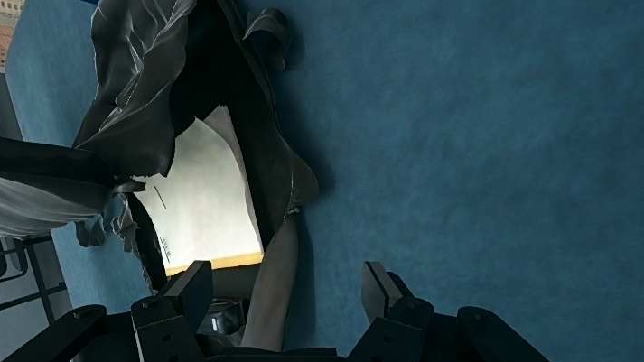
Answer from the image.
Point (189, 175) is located 9.1 in from the end effector's fingertips.
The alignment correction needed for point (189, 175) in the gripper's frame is 4.4 in to the left and 1.0 in up.
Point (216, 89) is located 8.9 in from the end effector's fingertips.
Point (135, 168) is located 3.7 in from the end effector's fingertips.
